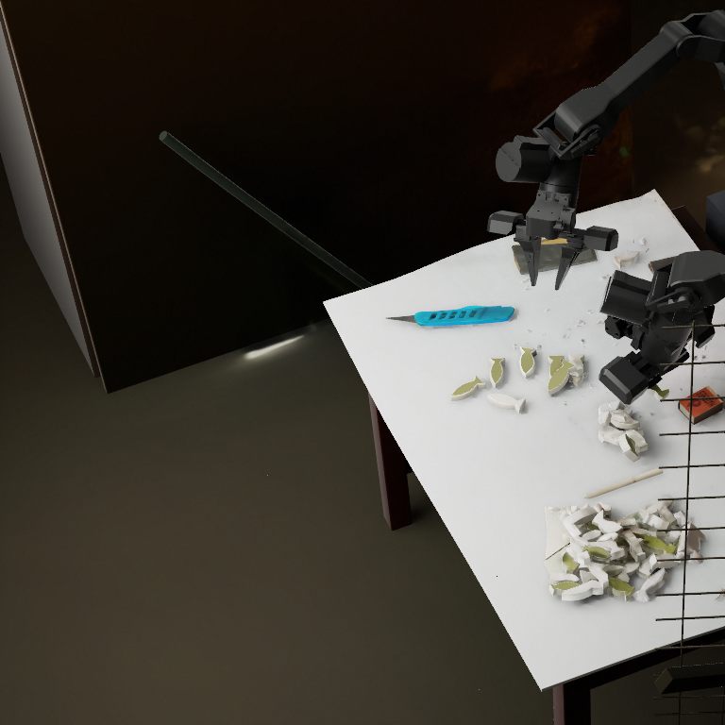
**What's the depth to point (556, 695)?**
Around 8.9 ft.

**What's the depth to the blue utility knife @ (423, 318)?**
Around 10.1 ft.

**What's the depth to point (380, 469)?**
Around 11.2 ft.

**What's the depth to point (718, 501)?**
Around 9.2 ft.

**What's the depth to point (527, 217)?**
Around 9.4 ft.

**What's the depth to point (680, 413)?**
Around 9.6 ft.

